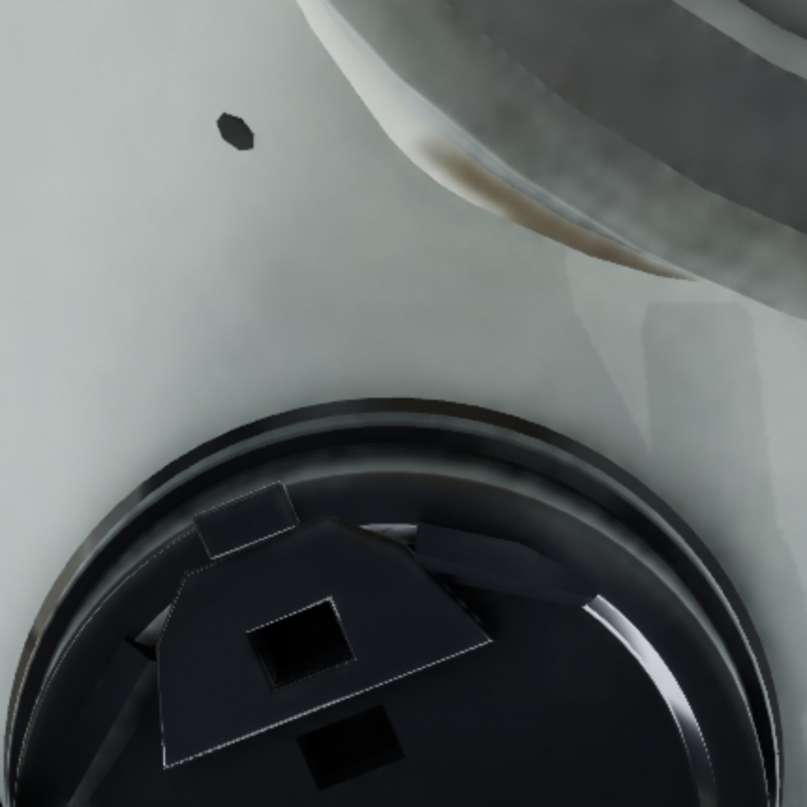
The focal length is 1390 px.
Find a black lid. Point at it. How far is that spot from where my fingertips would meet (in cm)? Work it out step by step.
Where the fingertips would meet: pixel (404, 770), depth ≈ 14.1 cm
Black lid: pixel (443, 747), depth ≈ 14.8 cm
Forward = object depth − fingertip depth = 14.8 − 14.1 = 0.7 cm
Right of the fingertips ≈ 0.4 cm
Down from the fingertips ≈ -0.1 cm
Straight-line distance = √(forward² + right² + down²) = √(0.7² + 0.4² + (-0.1)²) = 0.8 cm
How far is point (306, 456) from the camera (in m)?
0.150
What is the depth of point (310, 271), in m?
0.154
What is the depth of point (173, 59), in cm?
15.0
